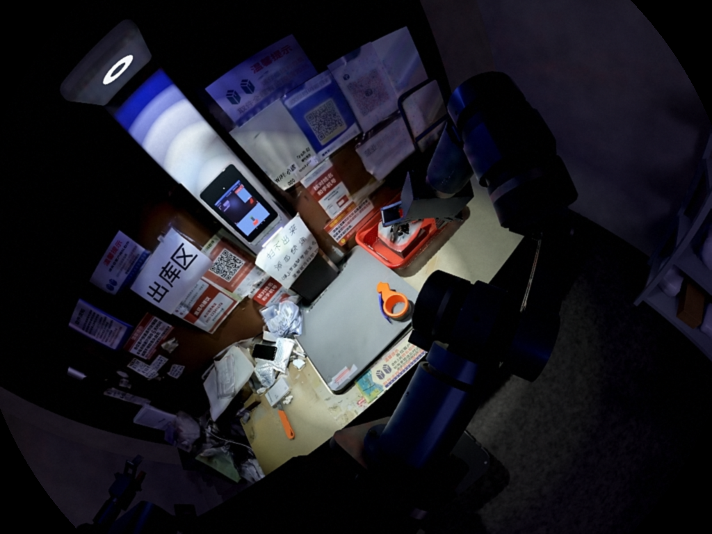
Depth-wise, the colourful printed strip located at (393, 360) or the large flat grey slab located at (328, 309): which comes first? Answer: the colourful printed strip
Which is further into the scene, the crumpled blue white mailer located at (289, 315) or the spot at pixel (304, 458)? Answer: the crumpled blue white mailer located at (289, 315)
What's the z-distance of the green bag located at (210, 457) from the camera? Answer: 100.0cm
Order the spot at pixel (156, 96) and the spot at pixel (336, 334) by distance to the camera: which is closest? Answer: the spot at pixel (156, 96)
In terms of distance from the camera, does the spot at pixel (124, 84) exceed the spot at pixel (527, 247)? Answer: no
How far apart are the green bag located at (210, 457) and the crumpled blue white mailer located at (289, 315) in real space, point to point? Answer: 95.2cm
